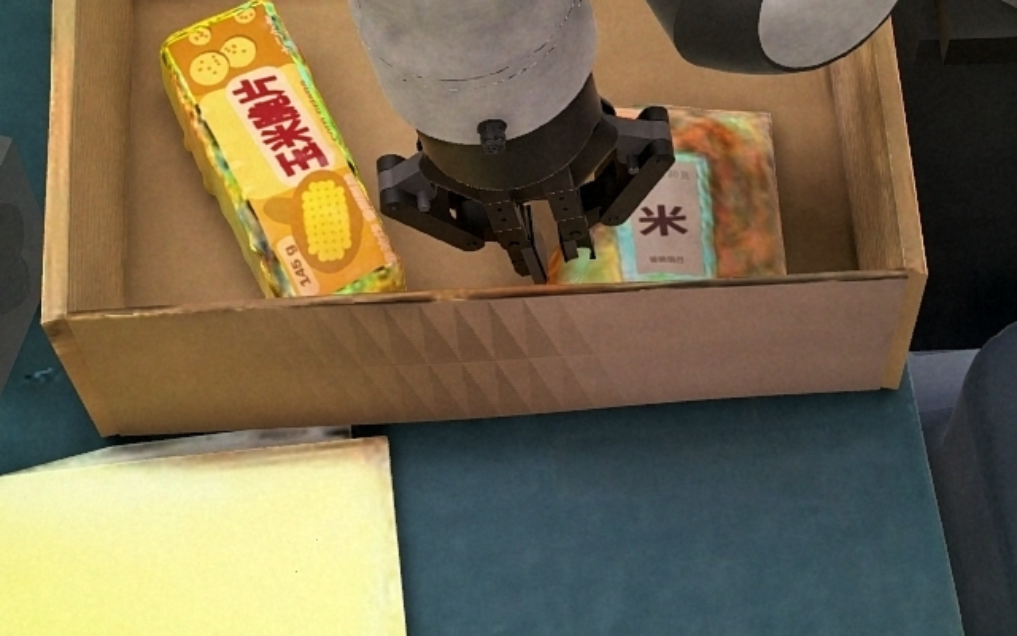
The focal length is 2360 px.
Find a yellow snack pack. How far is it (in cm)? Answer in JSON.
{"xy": [291, 178], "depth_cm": 107.0}
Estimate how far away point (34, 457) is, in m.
1.06
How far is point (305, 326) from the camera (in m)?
0.99
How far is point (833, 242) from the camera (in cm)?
110.5
